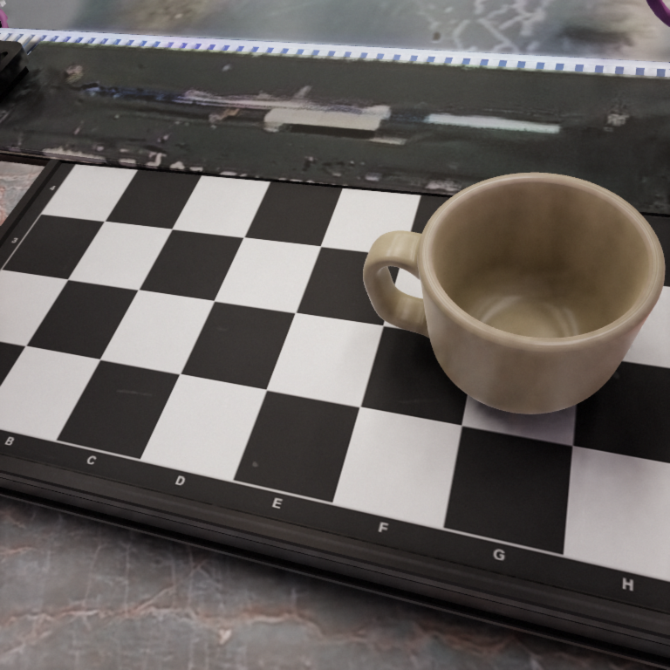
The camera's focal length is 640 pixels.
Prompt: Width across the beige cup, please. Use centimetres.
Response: 6.9 centimetres

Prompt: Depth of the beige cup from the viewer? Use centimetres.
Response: 16.6 centimetres

